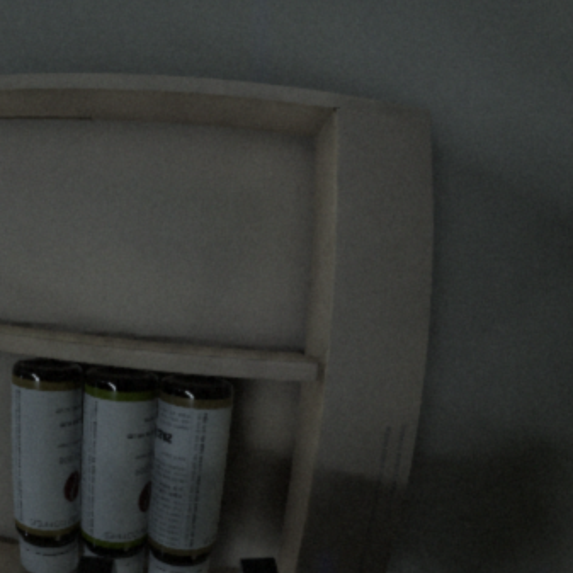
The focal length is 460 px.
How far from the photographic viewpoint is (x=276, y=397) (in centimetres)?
16.3

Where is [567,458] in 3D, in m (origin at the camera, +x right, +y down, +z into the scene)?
(0.147, 0.086, 0.196)

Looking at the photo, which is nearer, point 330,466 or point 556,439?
point 330,466

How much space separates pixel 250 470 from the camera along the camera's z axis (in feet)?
0.528

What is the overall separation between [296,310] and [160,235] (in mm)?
55

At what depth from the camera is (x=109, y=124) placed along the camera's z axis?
0.152m

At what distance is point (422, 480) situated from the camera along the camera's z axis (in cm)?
17.7

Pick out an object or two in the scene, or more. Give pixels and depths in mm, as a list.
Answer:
- white bottle (182, 446): 132 mm

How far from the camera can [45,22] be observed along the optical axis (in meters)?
0.148

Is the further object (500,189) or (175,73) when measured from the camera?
(500,189)

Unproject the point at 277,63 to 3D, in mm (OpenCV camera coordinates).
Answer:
(0, -87, 167)

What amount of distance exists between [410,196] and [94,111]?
11.3 cm

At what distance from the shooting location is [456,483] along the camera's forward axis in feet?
0.594

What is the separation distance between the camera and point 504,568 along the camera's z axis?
0.620ft

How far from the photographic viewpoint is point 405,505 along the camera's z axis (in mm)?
176

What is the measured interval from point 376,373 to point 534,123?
0.148m

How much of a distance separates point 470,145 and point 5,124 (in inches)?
7.52

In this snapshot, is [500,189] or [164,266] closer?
[164,266]
